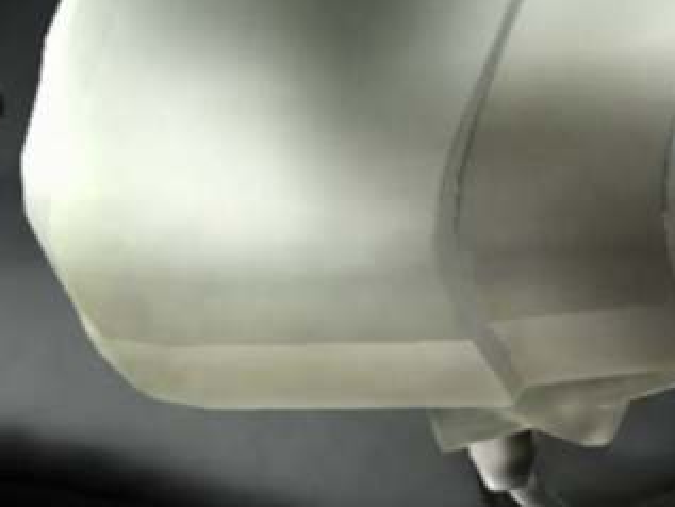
State how much farther from the camera the spot at pixel <450, 478> is than the spot at pixel <437, 429>. (Unit: m) Format: JSON
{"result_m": 0.074}

Depth to the spot at pixel <465, 77>, please. (Unit: m) Format: JSON
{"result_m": 0.093}

Give me the range from the camera to the spot at pixel <241, 503>. (Unit: m) Format: JSON
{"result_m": 0.206}

Looking from the camera, how much further away is the spot at pixel <205, 414> than the spot at pixel <79, 186>, in m? Format: JSON
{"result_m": 0.111}

quick q: the spot at pixel <147, 361> under 0.2 meters from the cam? Format: JSON
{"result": true}

